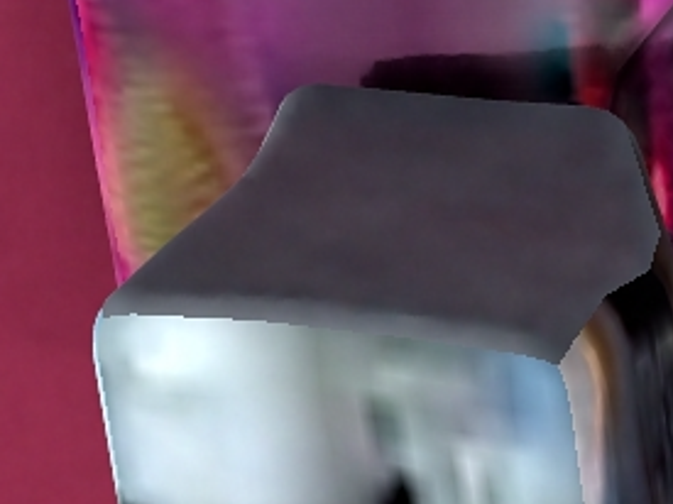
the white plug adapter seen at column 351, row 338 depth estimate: 7 cm.
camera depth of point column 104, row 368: 8 cm.
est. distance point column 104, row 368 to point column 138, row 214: 6 cm.
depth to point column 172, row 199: 13 cm.
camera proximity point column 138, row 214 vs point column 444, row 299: Point column 444, row 299.
